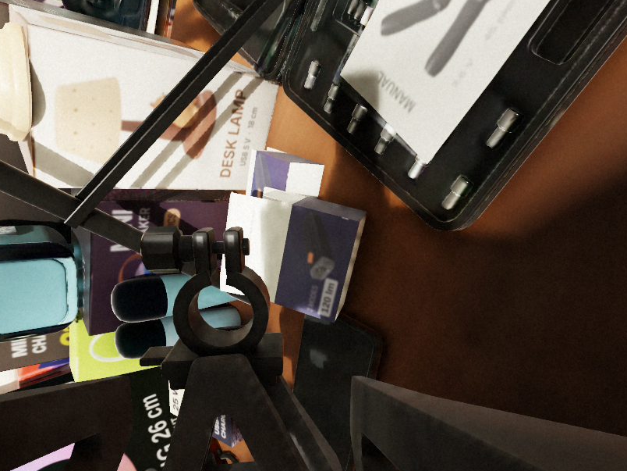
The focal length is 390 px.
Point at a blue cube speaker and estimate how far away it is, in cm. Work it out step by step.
Pixel: (36, 301)
Edges: (3, 225), (3, 341)
Size in the image = 341 - 225 = 116 px
Real size: about 9.8 cm
Depth = focal length * real size / size in the image = 390 * 9.8 / 116 = 32.9 cm
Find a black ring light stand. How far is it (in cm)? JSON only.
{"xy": [214, 59], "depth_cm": 24.2}
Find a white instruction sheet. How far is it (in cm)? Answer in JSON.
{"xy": [433, 52], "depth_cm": 20.5}
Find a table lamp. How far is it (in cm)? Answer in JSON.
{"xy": [10, 103], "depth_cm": 23.4}
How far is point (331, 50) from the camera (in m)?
0.265
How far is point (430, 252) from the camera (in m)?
0.239
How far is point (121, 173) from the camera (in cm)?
24.4
